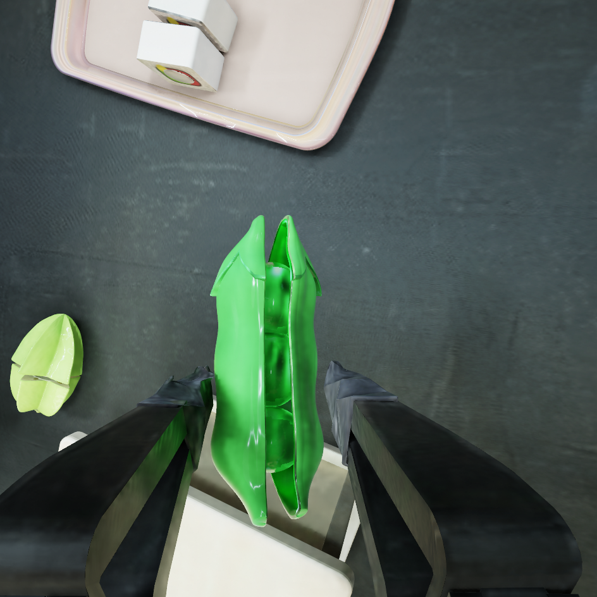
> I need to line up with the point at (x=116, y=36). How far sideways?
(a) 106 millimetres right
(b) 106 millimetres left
(b)
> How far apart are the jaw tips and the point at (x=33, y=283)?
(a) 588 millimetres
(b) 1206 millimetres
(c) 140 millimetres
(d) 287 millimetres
(d)
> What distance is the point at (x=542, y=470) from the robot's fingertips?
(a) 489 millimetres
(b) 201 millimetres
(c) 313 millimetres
(b)
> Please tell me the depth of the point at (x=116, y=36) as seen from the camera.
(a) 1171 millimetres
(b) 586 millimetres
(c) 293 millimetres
(c)
